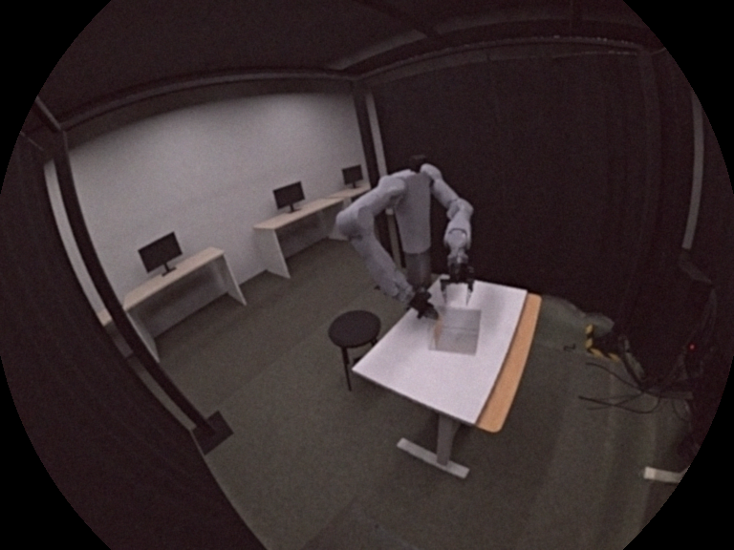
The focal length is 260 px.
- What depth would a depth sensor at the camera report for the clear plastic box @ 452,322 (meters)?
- around 0.93 m
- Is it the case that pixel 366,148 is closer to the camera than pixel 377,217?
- yes
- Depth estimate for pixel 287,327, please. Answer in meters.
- around 2.47 m
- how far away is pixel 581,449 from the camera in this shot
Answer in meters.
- around 0.84 m
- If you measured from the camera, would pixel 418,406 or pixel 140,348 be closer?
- pixel 140,348
